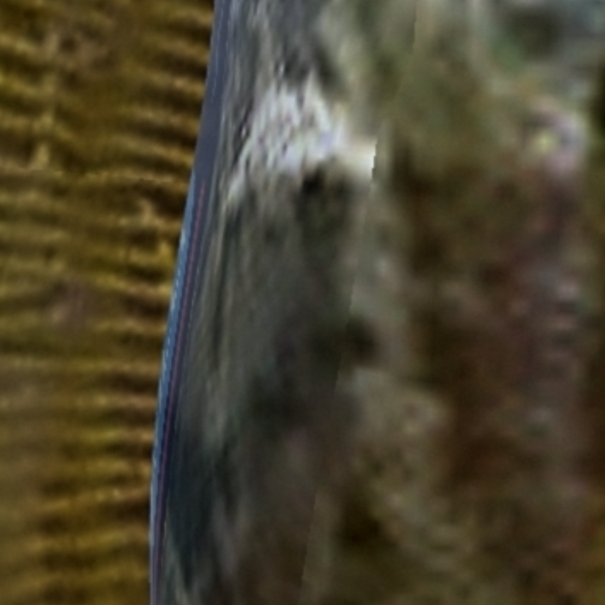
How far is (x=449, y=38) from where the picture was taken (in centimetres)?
9.7

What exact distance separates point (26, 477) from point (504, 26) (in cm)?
14.6

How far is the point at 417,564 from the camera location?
0.103 m

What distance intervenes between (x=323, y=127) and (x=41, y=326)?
0.122 meters

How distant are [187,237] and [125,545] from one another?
0.292 feet

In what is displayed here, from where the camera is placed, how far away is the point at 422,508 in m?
0.102

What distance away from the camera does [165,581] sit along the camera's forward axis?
13.6 centimetres

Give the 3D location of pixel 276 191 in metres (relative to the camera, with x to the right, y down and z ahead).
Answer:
(-0.002, -0.010, 0.112)

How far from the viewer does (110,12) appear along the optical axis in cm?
20.2

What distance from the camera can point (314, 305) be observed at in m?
0.106

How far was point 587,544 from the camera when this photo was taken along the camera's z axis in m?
0.104

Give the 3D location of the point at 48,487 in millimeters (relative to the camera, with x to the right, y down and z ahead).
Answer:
(-46, 33, 219)

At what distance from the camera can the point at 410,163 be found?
0.099 m

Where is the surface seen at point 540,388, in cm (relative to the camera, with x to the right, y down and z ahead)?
(1.9, 0.7, 10.0)

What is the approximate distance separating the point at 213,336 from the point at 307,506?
0.082 ft

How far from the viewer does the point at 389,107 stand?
100mm
